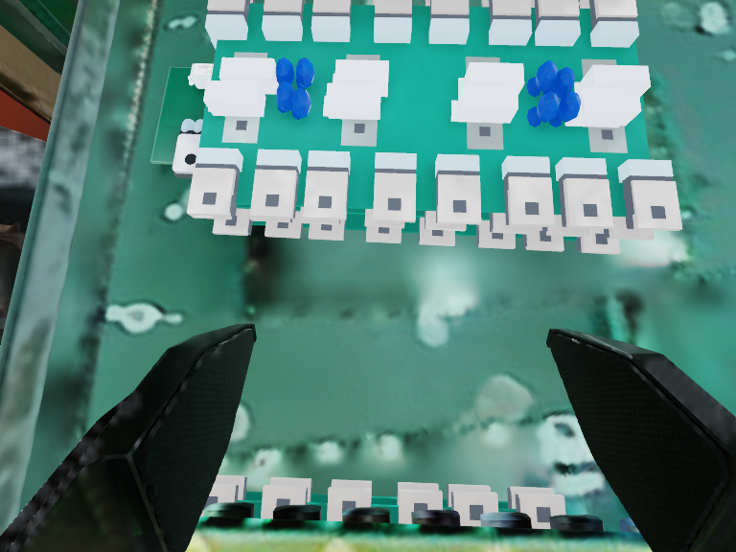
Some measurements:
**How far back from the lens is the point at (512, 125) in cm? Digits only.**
13.8

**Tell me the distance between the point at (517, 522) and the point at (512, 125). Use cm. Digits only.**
13.5

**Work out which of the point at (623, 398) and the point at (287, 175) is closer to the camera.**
point at (623, 398)

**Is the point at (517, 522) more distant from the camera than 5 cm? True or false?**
True.

